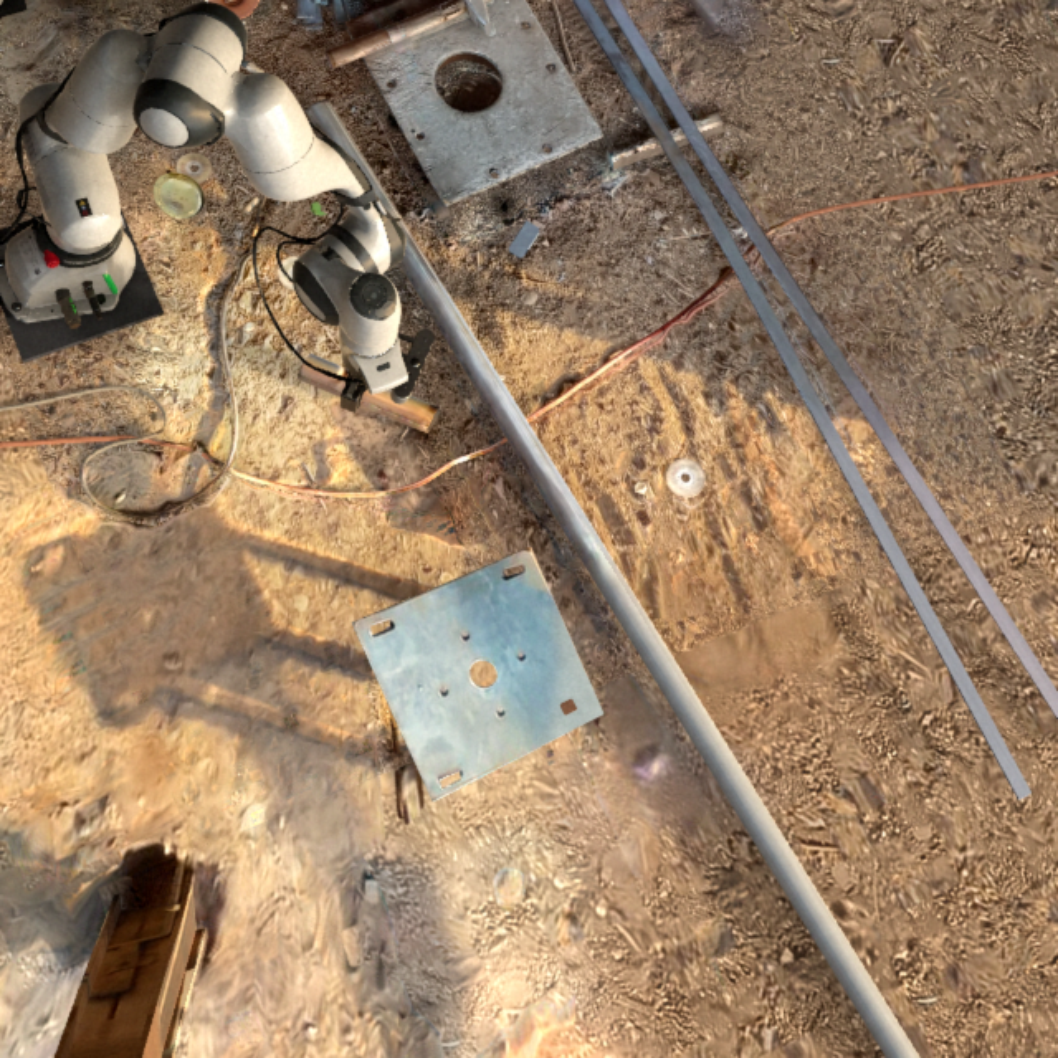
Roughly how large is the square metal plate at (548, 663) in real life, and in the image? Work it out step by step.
Physical size ≈ 29.6 cm
Edges: (392, 712), (568, 634)
Size in the image = √((568 - 392)² + (712 - 634)²) = 193 px
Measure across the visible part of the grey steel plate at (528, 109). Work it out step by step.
Physical size ≈ 30.3 cm
Edges: (403, 134), (560, 60)
Size in the image = √((560 - 403)² + (134 - 60)²) = 174 px
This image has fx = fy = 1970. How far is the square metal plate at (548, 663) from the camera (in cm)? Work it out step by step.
Depth = focal length × physical size / size in the image = 1970 × 29.6 / 193 = 302.1 cm
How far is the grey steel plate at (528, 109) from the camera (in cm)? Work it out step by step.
Depth = focal length × physical size / size in the image = 1970 × 30.3 / 174 = 343.1 cm
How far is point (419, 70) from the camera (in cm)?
333.4
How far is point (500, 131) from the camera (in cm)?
331.5
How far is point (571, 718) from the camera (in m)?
2.987
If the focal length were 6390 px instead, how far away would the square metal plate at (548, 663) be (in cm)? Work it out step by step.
Depth = focal length × physical size / size in the image = 6390 × 29.6 / 193 = 980.0 cm
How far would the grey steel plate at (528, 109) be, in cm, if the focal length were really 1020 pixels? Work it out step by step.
Depth = focal length × physical size / size in the image = 1020 × 30.3 / 174 = 177.6 cm
